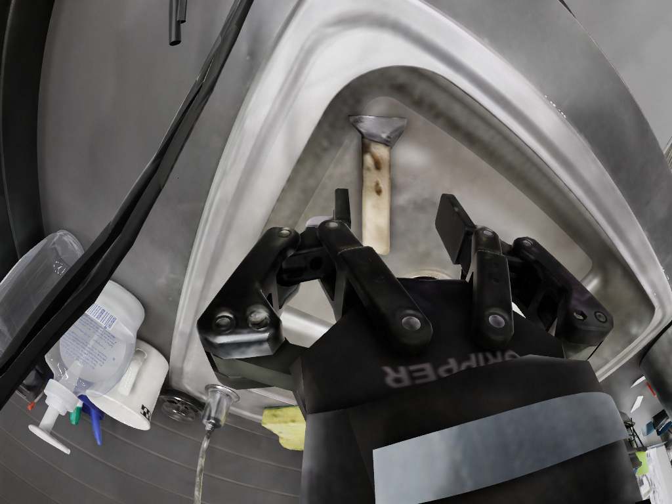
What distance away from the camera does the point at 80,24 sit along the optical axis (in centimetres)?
11.5

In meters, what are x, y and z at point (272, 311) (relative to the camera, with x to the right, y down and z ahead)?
(-0.017, 0.016, 0.082)

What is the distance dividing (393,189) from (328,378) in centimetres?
27.7

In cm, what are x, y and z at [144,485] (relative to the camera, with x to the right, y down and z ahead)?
(-27.0, 32.8, 28.7)

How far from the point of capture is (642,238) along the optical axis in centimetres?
17.5

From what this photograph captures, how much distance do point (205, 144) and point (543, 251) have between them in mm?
190

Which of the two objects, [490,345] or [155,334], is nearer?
[490,345]

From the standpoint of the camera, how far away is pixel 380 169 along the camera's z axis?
0.292 metres

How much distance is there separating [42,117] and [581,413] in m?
0.326

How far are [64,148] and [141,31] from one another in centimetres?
11.9

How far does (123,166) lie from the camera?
17.9 centimetres

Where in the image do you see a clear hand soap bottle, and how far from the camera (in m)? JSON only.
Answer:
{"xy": [95, 352], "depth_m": 0.193}

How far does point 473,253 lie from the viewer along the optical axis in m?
0.110

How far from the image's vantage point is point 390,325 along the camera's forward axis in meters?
0.074

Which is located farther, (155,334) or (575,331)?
(155,334)

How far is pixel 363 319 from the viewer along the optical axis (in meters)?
0.084

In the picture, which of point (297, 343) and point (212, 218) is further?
point (297, 343)

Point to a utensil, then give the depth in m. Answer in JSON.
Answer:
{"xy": [377, 151], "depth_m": 0.282}

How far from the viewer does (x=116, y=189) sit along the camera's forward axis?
0.190 m
